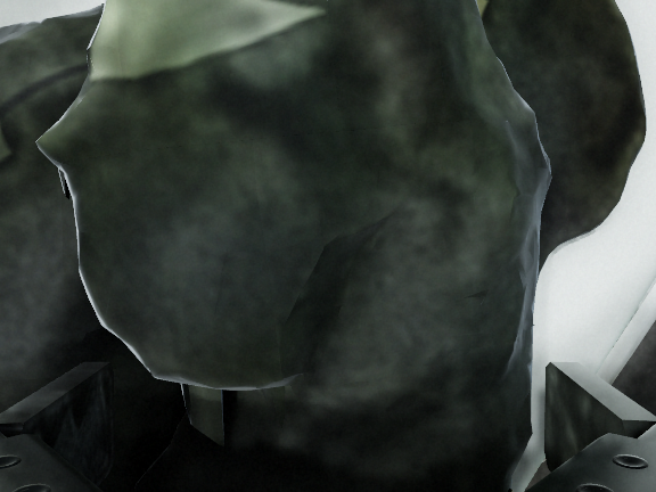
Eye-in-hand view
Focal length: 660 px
Looking at this photo, what's the depth of the point at <546, 39>?
A. 36.0 cm
B. 17.9 cm
B

Could you work out the distance between the point at <546, 39> and the point at <420, 74>?
A. 12.6 cm
B. 7.2 cm
B

Give me the range from the camera to the point at <420, 74>.
A. 17.7 cm
B. 24.7 cm
C. 12.6 cm
C

Estimate the camera's range to the point at <474, 448>.
A. 8.2 cm
B. 15.1 cm
B

What's the camera's distance to the point at <618, 206>?
A. 19.1 cm
B. 6.5 cm
C. 11.1 cm
A

Estimate the camera's range to the point at <336, 329>.
A. 2.8 cm
B. 4.7 cm
C. 14.1 cm
D. 8.2 cm
C

What's the z-distance of the point at <367, 391> from the camera?
A. 23.0 cm
B. 37.5 cm
C. 14.1 cm
C

How far from the camera would you say the point at <624, 390> is?
A. 104.2 cm
B. 51.8 cm
A

